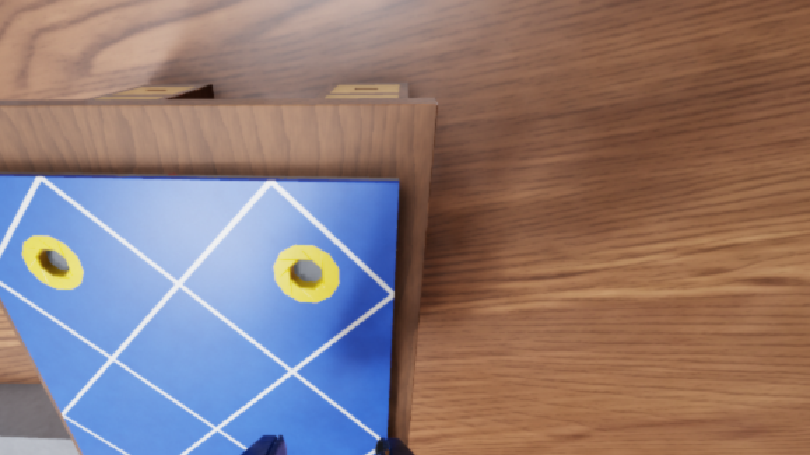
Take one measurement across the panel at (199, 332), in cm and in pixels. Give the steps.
Real size ≈ 12.3 cm
Edges: (16, 329), (391, 337)
Size in pixels = √((391 - 16)² + (337 - 329)²) = 375 px
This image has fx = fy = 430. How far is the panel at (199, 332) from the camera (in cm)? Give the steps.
Distance from the camera = focal length · real size / size in pixels = 430 · 12.3 / 375 = 14.1 cm
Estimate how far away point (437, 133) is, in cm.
21.1
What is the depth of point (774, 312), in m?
0.238
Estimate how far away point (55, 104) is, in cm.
11.2
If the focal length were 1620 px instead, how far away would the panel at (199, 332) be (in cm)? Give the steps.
Distance from the camera = focal length · real size / size in pixels = 1620 · 12.3 / 375 = 53.1 cm
